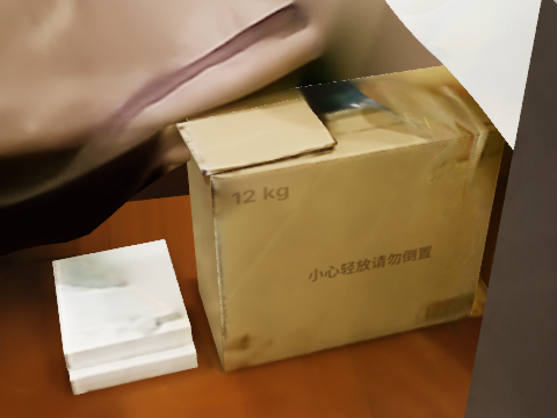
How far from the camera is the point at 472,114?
74.7cm

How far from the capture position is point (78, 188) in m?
0.767

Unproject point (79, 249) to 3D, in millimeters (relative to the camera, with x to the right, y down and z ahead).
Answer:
(-235, 47, 972)

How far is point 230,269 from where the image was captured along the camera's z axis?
2.415 ft

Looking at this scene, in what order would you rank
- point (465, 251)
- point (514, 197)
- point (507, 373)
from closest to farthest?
point (514, 197), point (507, 373), point (465, 251)

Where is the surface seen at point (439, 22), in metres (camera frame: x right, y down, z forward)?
(0.125, -0.145, 0.641)

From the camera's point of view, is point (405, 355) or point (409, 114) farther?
point (405, 355)

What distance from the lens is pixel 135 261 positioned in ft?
2.895

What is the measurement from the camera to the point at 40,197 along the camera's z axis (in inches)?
30.45

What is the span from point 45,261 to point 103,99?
279 millimetres

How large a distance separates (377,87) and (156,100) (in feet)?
0.692

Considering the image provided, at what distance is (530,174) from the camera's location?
38.1 centimetres

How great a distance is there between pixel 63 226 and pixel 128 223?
0.732ft

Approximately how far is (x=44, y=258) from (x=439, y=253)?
45.8 centimetres

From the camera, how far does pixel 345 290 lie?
794 mm

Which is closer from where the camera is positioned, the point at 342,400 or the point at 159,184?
the point at 342,400

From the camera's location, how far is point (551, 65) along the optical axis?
13.71 inches
